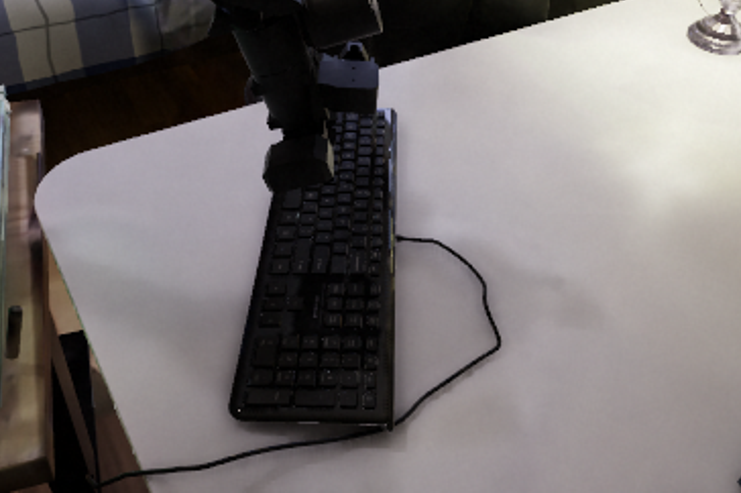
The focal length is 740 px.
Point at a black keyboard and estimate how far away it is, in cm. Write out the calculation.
Location: (310, 253)
Endpoints: (258, 264), (394, 270)
Apparent size = √((394 - 258)² + (270 - 264)²) = 136 px
Physical size ≈ 13.9 cm
Depth = focal length × physical size / apparent size = 740 × 13.9 / 136 = 75.6 cm
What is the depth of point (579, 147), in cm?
95.1
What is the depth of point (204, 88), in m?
2.311
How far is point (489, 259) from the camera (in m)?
0.788
